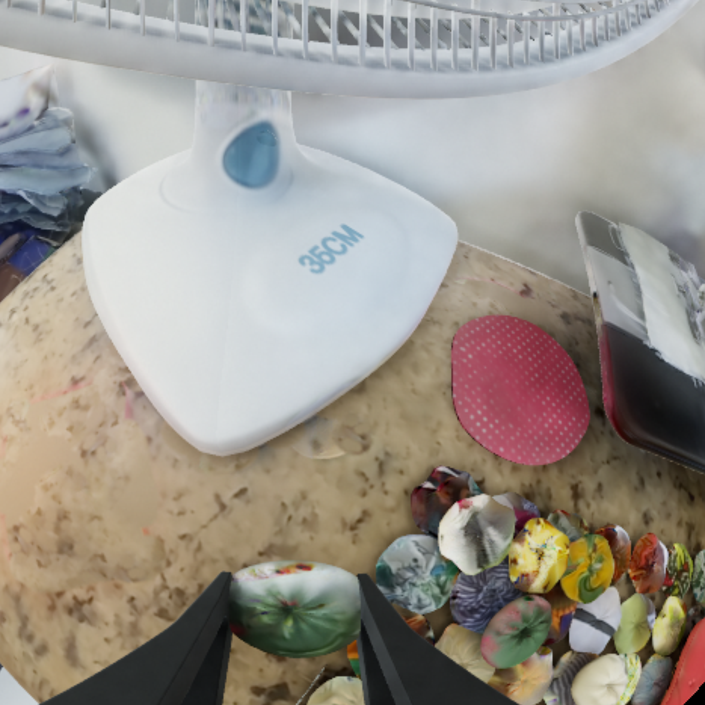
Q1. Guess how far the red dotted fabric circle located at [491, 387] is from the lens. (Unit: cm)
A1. I'd estimate 20.1 cm.

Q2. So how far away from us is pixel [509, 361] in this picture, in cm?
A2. Roughly 21.3 cm from the viewpoint.

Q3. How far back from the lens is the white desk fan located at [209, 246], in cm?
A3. Somewhere near 17.4 cm.

